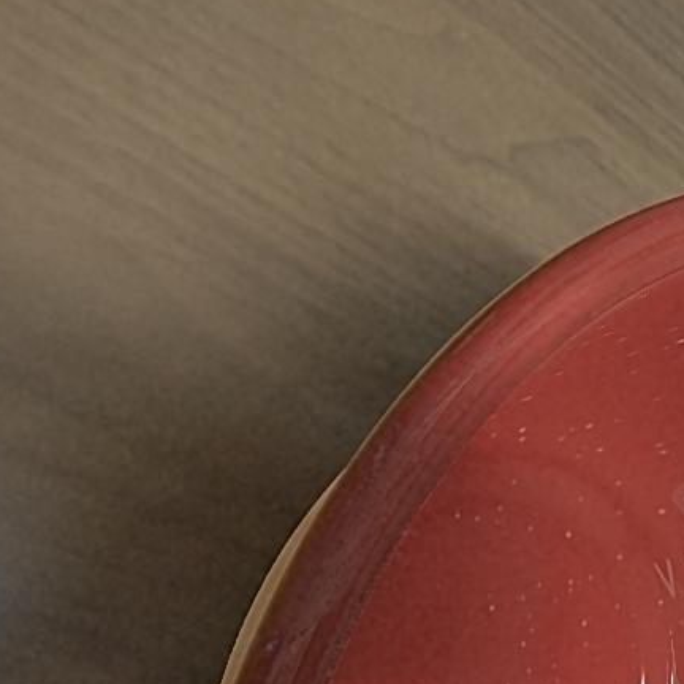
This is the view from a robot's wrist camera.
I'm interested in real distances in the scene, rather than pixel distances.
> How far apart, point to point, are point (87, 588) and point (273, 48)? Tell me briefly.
Somewhere around 0.110 m.
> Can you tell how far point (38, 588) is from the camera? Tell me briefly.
0.129 m from the camera.
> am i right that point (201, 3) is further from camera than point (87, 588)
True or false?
true
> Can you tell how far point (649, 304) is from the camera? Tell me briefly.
That's 0.107 m.
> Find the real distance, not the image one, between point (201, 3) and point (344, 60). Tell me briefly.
Just about 0.032 m.
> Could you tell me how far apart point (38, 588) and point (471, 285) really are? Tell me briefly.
Somewhere around 0.114 m.
